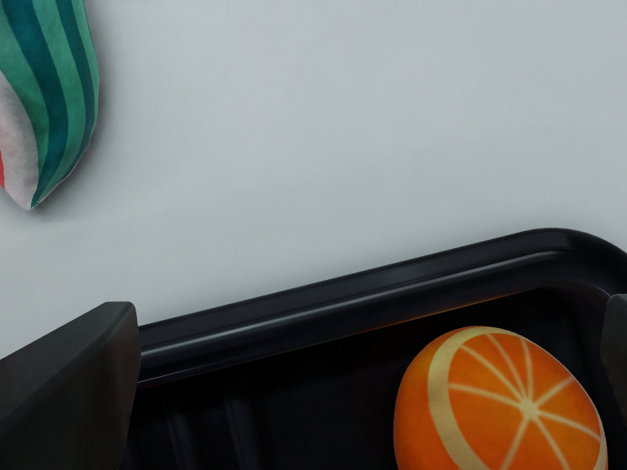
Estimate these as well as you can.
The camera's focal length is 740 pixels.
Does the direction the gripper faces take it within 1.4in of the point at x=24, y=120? No
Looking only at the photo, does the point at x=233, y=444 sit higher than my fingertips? No.
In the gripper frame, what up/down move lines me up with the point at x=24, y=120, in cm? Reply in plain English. The gripper's vertical error to the point at x=24, y=120, expressed in its own frame, is 1.1cm up.
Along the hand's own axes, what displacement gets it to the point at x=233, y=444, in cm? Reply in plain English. In the gripper's own frame, the offset from the fingertips to the point at x=233, y=444 is 2.9cm to the left, 8.5cm down and 8.1cm forward.
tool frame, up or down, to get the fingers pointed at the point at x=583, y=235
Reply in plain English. To aim directly at the point at x=583, y=235, the end effector must shift, in its own frame, down.
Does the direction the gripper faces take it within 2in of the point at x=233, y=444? No
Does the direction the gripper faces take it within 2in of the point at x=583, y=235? No
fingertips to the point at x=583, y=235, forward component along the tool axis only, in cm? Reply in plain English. The approach depth from the fingertips to the point at x=583, y=235 is about 9.2cm.
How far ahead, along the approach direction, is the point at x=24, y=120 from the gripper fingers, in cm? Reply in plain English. The remaining forward travel before the fingers are even with the point at x=24, y=120 is 8.4cm.
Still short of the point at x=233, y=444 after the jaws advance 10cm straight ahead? No
